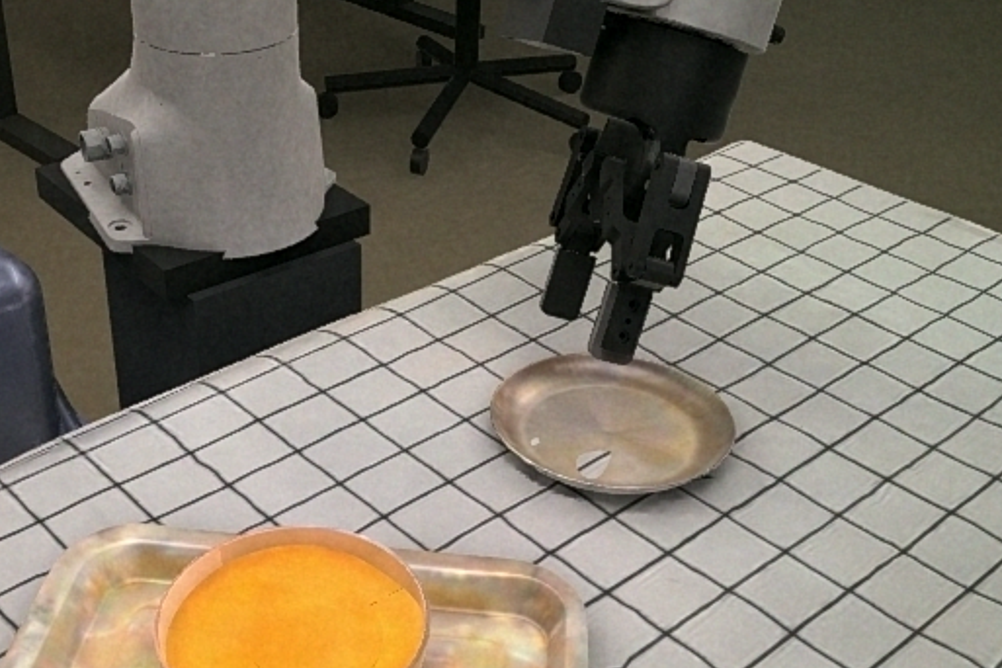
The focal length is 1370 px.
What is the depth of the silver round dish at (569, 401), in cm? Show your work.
Physical span: about 13.9 cm
Edges: (490, 413), (736, 434)
Span in the image = sqrt((736 - 490)^2 + (434 - 413)^2) = 247 px
Distance from the camera = focal length * physical span / span in the image = 1370 * 13.9 / 247 = 77.1 cm
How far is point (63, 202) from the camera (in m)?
1.021
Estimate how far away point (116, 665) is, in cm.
62.8
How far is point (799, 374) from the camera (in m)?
0.850
